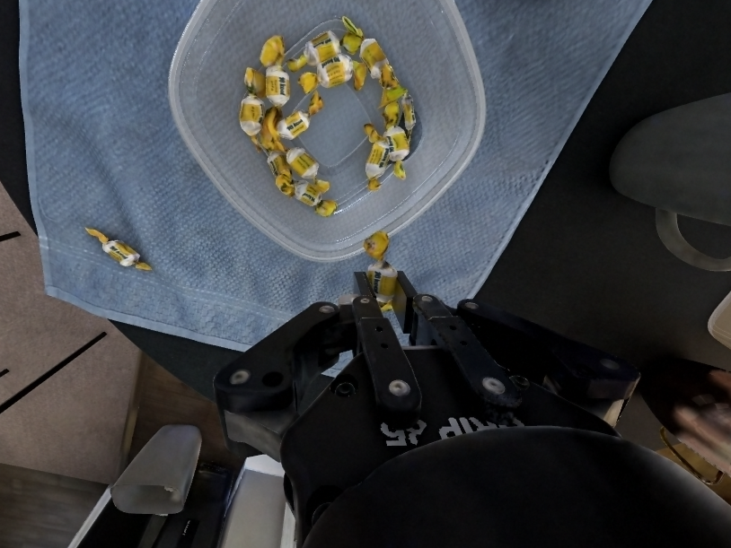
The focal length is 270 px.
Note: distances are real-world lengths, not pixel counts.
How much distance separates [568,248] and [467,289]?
0.342 ft

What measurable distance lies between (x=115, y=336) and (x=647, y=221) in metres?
1.588

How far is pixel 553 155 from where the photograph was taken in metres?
0.250

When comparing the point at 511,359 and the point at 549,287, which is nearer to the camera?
the point at 511,359

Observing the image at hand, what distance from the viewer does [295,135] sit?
0.204m

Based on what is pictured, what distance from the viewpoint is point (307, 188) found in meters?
0.215

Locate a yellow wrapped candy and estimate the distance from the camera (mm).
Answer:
[383, 274], 160 mm

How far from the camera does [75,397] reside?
3.855 feet

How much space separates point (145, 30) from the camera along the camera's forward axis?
172mm

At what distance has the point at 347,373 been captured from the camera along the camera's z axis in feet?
0.289

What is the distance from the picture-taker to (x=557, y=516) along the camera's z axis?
1.28 inches

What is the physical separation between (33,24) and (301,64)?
0.186 m

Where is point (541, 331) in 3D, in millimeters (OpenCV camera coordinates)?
(65, 21, 112)

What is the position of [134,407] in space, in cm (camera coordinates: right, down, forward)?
(-112.5, 63.8, 123.1)

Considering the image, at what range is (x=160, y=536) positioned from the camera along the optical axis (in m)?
1.109

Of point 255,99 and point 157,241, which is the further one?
point 157,241

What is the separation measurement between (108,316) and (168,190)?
150 mm

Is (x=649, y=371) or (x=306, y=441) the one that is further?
(x=649, y=371)
